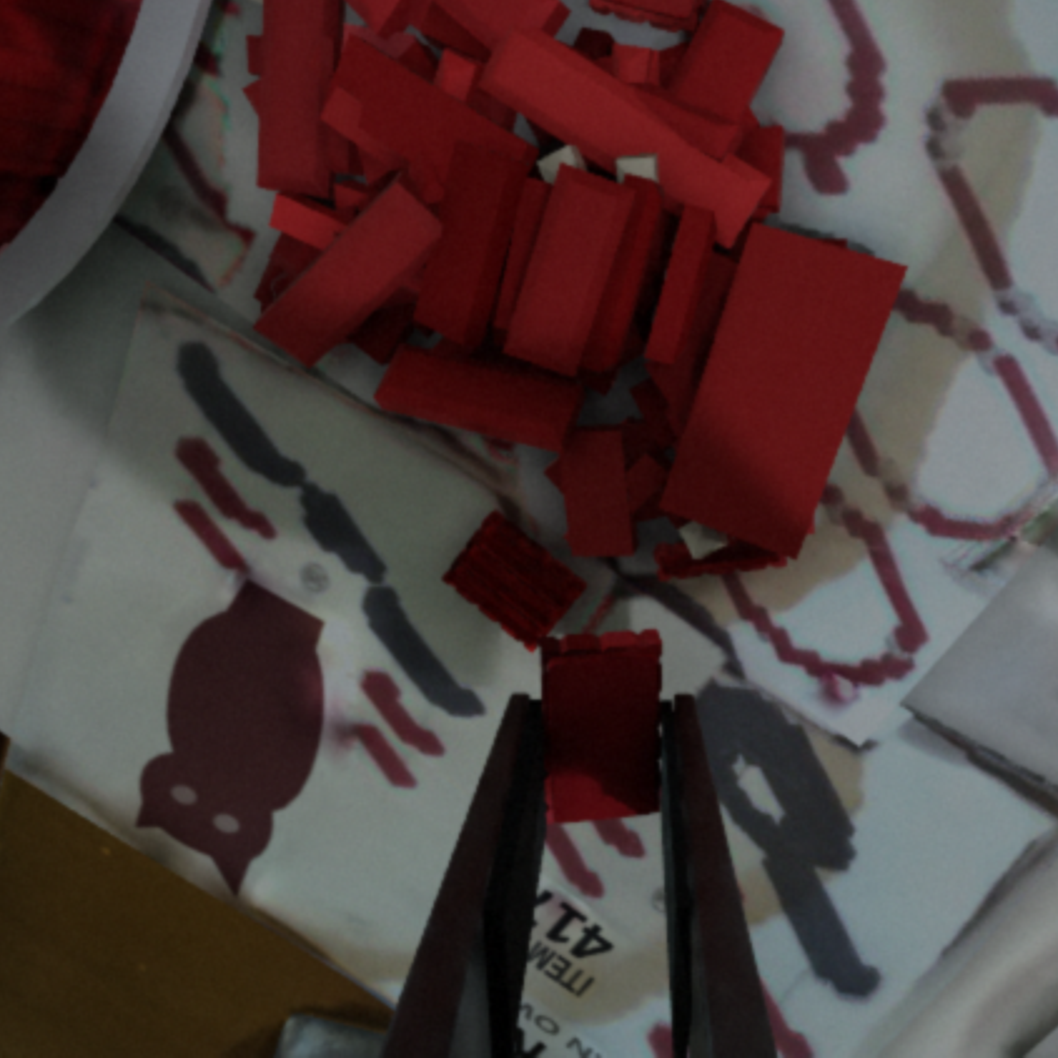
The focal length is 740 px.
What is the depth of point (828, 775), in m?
0.200
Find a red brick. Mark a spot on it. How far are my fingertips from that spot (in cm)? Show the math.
Where the fingertips would meet: at (602, 756), depth ≈ 15.7 cm
Red brick: at (618, 705), depth ≈ 14.7 cm
Ahead = object depth - fingertip depth = 14.7 - 15.7 = -1.0 cm
Right of the fingertips ≈ 0.3 cm
Down from the fingertips ≈ -1.4 cm
Total distance = sqrt(ahead^2 + right^2 + down^2) = sqrt((-1.0)^2 + 0.3^2 + (-1.4)^2) = 1.7 cm
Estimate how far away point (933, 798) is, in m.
0.195
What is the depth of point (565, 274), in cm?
15.4
